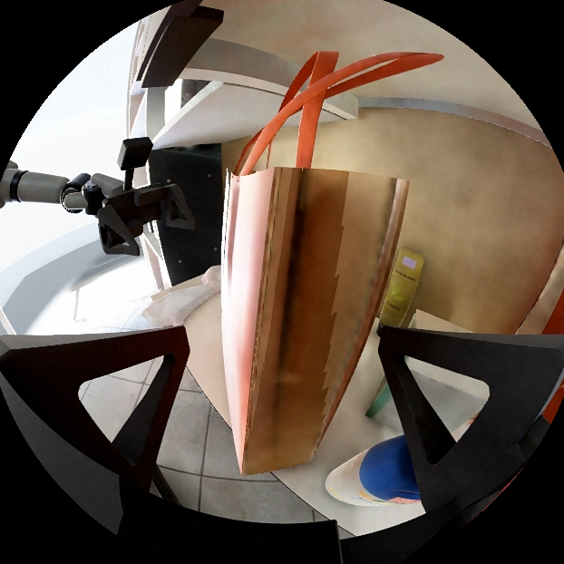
**Question:** what depth is the yellow cosmetic tube at x=402, y=289 at
(Unit: centimeters) Tell me briefly.
**Answer:** It's about 25.0 cm away.

**Question:** The paper gift bag at x=304, y=354 — depth? (Unit: centimeters) Tell me briefly.
**Answer:** About 7.3 cm.

**Question:** Estimate how far from the lens the spot at x=83, y=377 is. (Unit: centimeters) Tell me briefly.
**Answer:** Looks like 2.9 cm.

**Question:** Where along the depth axis is the spot at x=322, y=96, counting from the camera? (Unit: centimeters) Tell me briefly.
**Answer:** Looks like 6.7 cm.

**Question:** Tell me the distance between the camera and the spot at x=296, y=81. (Unit: centimeters) Tell me briefly.
**Answer:** It's about 10.2 cm away.

**Question:** what's the real distance the paper gift bag at x=304, y=354 to the yellow cosmetic tube at x=402, y=289
(Unit: centimeters) Tell me briefly.
**Answer:** Approximately 23.6 cm.

**Question:** Which is at less depth: the spot at x=393, y=412 or the spot at x=382, y=452? Tell me briefly.
**Answer:** The spot at x=382, y=452 is the nearer one.

**Question:** From where this photo was taken, how far away is the spot at x=377, y=468? (Unit: centimeters) Tell me briefly.
**Answer:** Depth: 6.1 cm.

